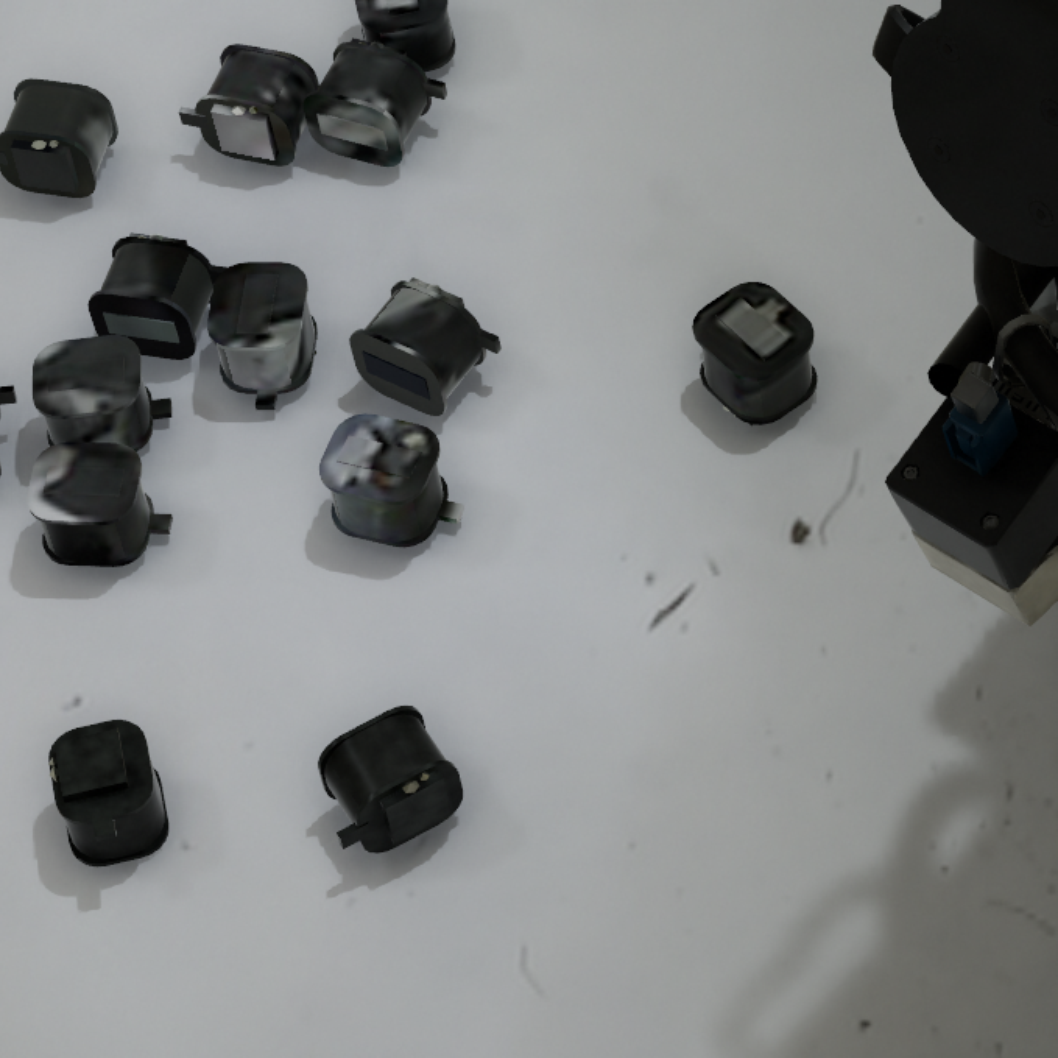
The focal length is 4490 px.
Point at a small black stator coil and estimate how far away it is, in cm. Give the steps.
Location: (391, 761)
Edges: (356, 727), (414, 836)
Apparent size = √((414 − 356)² + (836 − 727)²) = 123 px
Physical size ≈ 3.0 cm
Depth = focal length × physical size ÷ apparent size = 4490 × 3.0 ÷ 123 = 109.5 cm
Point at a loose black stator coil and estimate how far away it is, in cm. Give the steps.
Location: (384, 114)
Edges: (334, 152), (405, 51)
Apparent size = √((405 − 334)² + (152 − 51)²) = 123 px
Physical size ≈ 3.5 cm
Depth = focal length × physical size ÷ apparent size = 4490 × 3.5 ÷ 123 = 127.8 cm
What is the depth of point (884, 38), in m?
0.910
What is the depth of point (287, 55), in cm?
122.0
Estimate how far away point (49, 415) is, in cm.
116.0
